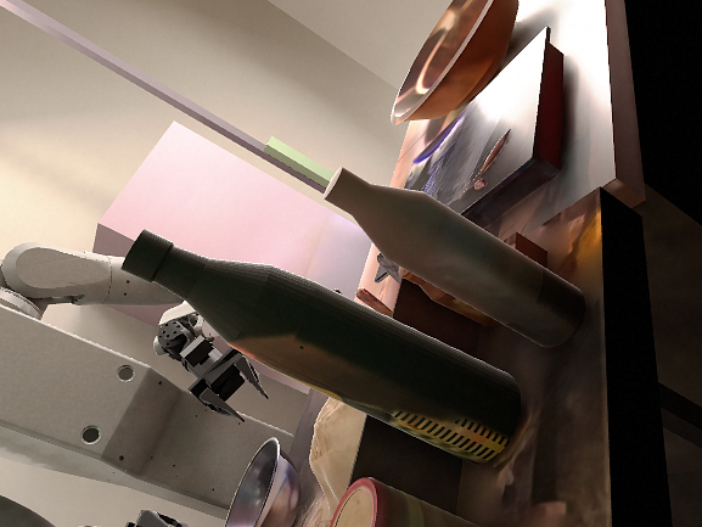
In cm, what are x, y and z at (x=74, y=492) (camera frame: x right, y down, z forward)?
(-98.4, 81.9, 193.2)

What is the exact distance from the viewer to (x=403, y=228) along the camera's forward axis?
0.382m

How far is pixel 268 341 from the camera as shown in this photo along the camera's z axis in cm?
38.2

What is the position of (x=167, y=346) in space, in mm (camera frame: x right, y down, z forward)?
(-324, 147, 949)

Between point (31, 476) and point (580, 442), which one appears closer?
point (580, 442)

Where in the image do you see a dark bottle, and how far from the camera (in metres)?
(369, 368), 0.395 metres

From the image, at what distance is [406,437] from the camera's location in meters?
0.464

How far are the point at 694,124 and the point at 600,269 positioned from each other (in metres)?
0.421

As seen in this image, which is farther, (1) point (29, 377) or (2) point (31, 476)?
(2) point (31, 476)

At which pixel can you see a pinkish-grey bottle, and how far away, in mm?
[459, 257], 391 mm

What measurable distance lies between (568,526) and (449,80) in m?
0.779

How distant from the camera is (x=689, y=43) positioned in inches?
33.75

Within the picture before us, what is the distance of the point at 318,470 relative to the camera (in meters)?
0.687

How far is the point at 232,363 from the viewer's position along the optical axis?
2.925 feet

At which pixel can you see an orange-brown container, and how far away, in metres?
[428, 94], 0.942 metres

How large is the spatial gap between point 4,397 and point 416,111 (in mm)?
880

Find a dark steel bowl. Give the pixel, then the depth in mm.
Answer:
(267, 508), 764 mm

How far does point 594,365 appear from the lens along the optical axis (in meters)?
0.390

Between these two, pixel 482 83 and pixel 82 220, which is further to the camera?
pixel 82 220

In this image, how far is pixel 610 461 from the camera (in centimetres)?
33.8

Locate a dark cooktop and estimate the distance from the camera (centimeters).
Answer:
[537, 119], 63.1 centimeters

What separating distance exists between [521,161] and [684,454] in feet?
2.688
